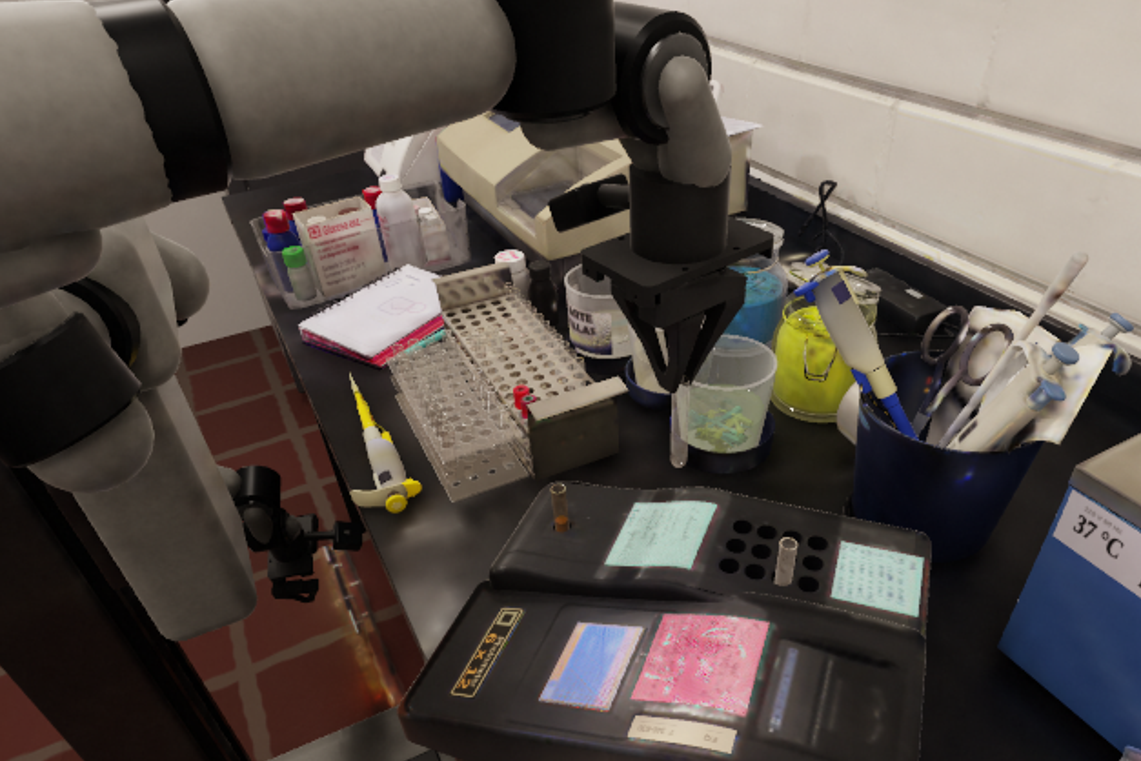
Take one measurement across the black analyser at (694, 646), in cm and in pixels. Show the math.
Actual size ≈ 31.9 cm
Endpoints: (487, 574), (920, 726)
Size in pixels = √((920 - 487)² + (726 - 574)²) = 459 px
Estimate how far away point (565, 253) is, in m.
1.019
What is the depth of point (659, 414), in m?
0.859
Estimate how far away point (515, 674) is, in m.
0.528
